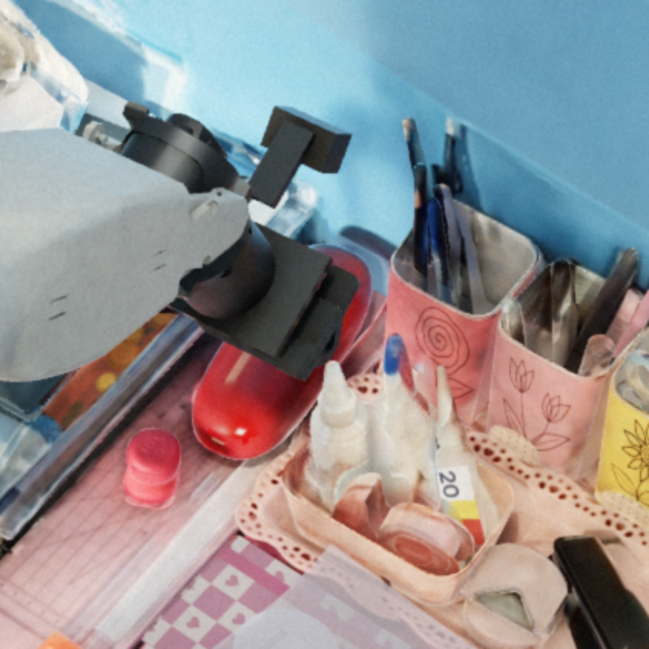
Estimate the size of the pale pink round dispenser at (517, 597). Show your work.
True size ≈ 6.5 cm
Edge pixels: (483, 648), (544, 557)
Size in the image = √((544 − 483)² + (648 − 557)²) = 110 px
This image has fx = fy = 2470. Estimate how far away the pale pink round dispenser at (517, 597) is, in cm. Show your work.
Distance = focal length × true size / size in the image = 2470 × 6.5 / 110 = 146.0 cm
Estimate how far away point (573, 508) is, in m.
1.481
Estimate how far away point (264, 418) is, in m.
1.475
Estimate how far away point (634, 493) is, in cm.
146.6
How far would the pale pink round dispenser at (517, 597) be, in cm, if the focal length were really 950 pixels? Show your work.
Distance = focal length × true size / size in the image = 950 × 6.5 / 110 = 56.1 cm
